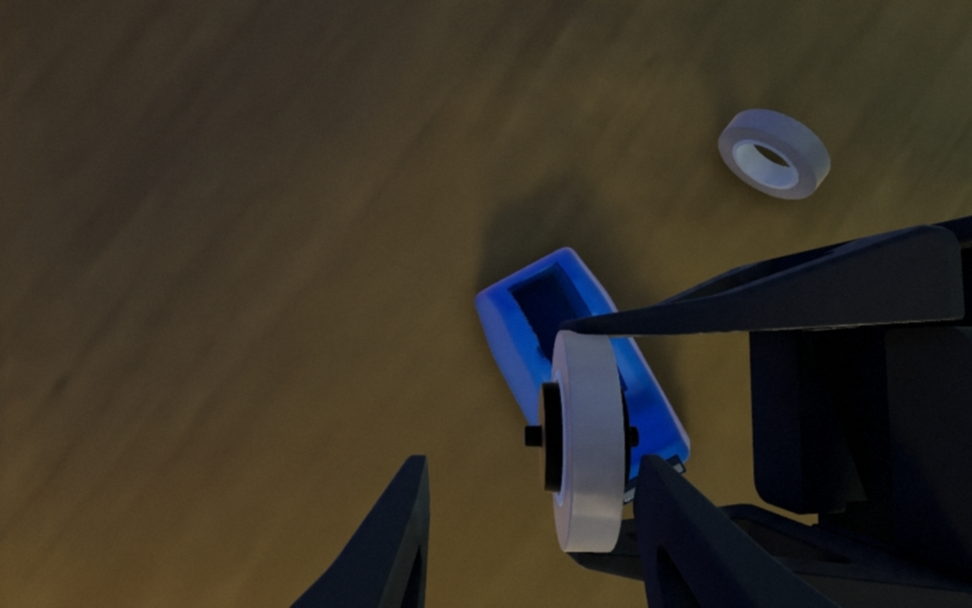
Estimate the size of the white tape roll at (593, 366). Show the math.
True size ≈ 4.4 cm
Edges: (587, 334), (589, 551)
Size in the image = √((589 - 587)² + (551 - 334)²) = 217 px
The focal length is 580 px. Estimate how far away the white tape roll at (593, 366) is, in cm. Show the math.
Distance = focal length · true size / size in the image = 580 · 4.4 / 217 = 11.8 cm
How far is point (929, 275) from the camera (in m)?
0.117
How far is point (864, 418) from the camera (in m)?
0.166
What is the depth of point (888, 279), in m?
0.118
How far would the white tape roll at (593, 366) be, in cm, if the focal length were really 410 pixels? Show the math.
Distance = focal length · true size / size in the image = 410 · 4.4 / 217 = 8.3 cm
